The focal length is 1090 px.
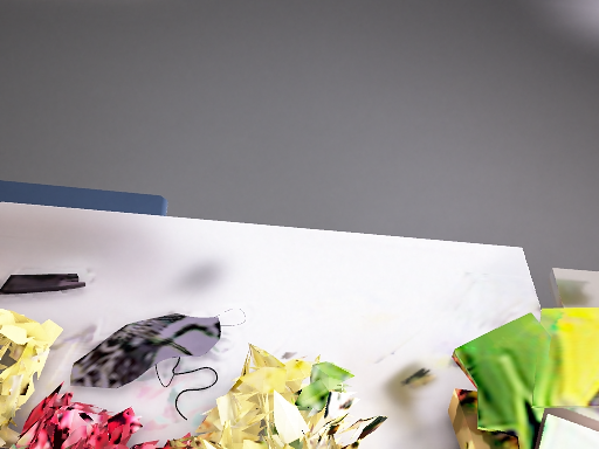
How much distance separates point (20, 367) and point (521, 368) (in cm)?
53.4

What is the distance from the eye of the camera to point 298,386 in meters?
1.168

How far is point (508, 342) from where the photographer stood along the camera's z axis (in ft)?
3.961

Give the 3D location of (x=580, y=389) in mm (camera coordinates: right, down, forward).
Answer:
(300, 177, 1165)

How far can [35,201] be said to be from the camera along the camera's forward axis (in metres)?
1.853

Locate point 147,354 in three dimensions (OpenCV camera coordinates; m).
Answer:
(-0.165, 0.142, 1.191)

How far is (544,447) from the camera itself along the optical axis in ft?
3.642

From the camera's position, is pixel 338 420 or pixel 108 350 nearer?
pixel 338 420

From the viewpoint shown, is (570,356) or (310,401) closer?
(310,401)

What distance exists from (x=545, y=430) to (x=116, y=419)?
1.442 ft

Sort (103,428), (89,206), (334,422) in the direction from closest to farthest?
(334,422), (103,428), (89,206)

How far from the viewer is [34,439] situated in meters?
1.072

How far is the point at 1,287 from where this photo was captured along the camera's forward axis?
126.4 centimetres

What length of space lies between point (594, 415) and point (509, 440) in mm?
99

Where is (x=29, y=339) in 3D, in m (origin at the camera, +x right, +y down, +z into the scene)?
(-0.289, 0.123, 1.168)

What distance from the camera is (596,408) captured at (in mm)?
1171

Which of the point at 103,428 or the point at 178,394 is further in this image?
the point at 178,394

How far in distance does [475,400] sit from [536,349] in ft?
0.300

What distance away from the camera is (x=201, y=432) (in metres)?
1.139

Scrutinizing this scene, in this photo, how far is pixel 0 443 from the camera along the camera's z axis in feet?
3.557

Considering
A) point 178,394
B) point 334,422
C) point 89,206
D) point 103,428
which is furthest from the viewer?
point 89,206

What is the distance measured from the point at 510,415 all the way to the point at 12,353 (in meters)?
0.539

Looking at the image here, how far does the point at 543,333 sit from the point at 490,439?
0.149 m
